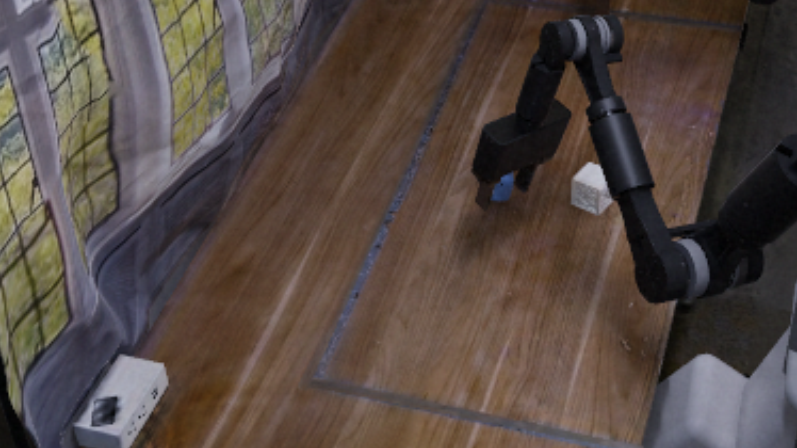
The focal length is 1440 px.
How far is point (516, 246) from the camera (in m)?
2.23
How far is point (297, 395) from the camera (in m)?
2.02
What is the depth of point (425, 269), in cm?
220.2
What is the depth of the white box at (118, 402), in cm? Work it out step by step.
True span ≈ 8.2 cm
Edge pixels: (96, 388), (146, 420)
Apparent span = √((146 − 96)² + (420 − 388)²) = 59 px
Distance from the camera = focal length × true span ÷ apparent span = 1440 × 8.2 ÷ 59 = 200.1 cm
